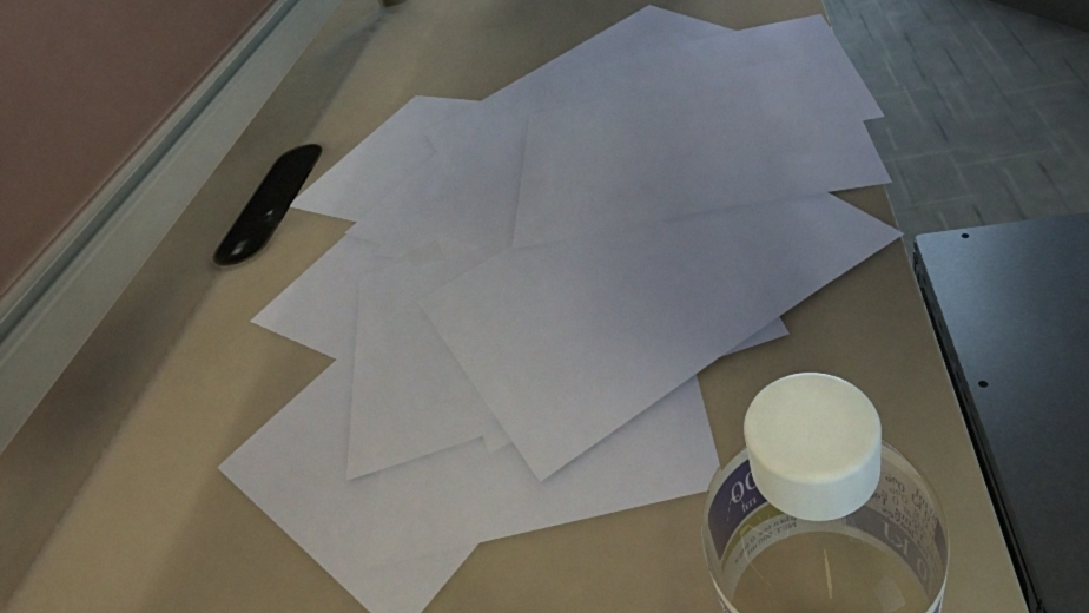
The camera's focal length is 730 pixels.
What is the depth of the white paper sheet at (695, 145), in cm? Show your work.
Real size ≈ 29.6 cm
Endpoints: (522, 176), (861, 116)
Size in pixels = √((861 − 522)² + (176 − 116)²) = 344 px
Distance from the camera = focal length × real size ÷ size in pixels = 730 × 29.6 ÷ 344 = 62.8 cm
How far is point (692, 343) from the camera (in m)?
0.469
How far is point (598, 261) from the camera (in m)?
0.550
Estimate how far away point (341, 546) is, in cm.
43.1
